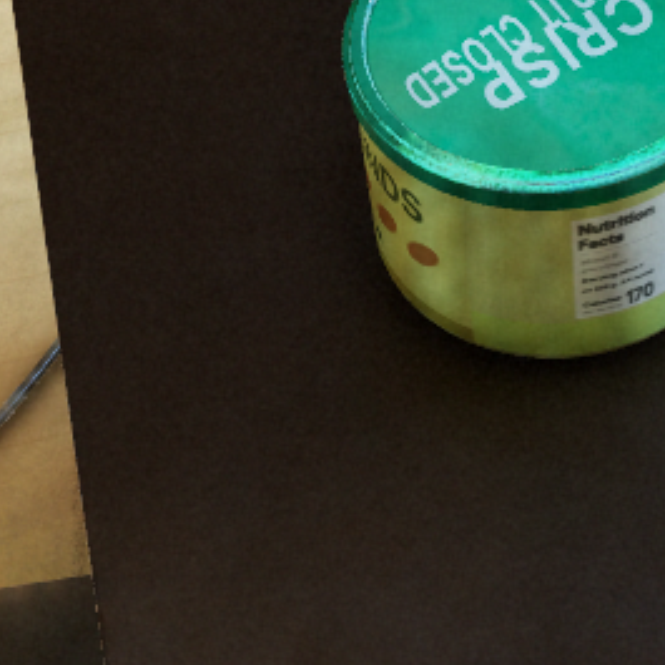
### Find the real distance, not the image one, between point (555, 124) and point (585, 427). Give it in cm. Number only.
7.1

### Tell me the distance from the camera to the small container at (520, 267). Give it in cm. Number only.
49.6

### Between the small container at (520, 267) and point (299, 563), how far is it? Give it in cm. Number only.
7.8

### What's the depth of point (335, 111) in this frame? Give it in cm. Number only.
57.4

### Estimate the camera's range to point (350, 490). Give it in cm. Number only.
51.0

